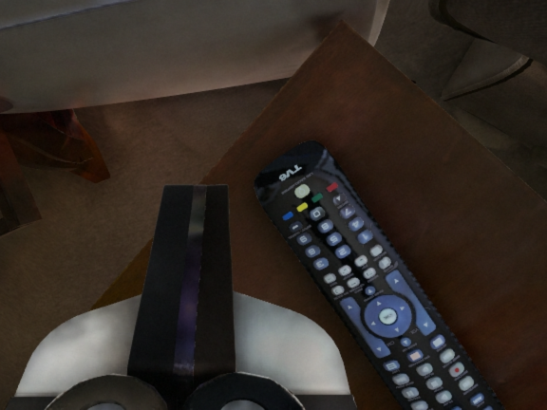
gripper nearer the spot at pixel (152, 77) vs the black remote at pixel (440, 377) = black remote
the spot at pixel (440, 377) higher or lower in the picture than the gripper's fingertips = lower
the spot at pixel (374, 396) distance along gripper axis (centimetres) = 11
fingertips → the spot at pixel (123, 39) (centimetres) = 23
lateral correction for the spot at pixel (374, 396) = right
